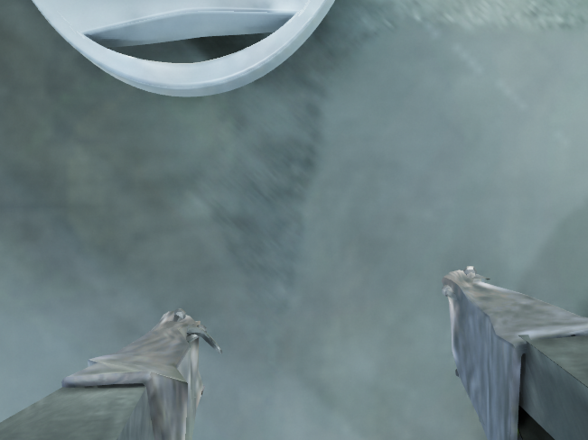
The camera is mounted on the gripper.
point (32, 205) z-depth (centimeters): 23
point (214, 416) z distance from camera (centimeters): 23
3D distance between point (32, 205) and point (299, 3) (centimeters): 9
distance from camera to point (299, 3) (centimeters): 18
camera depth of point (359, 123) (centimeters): 23
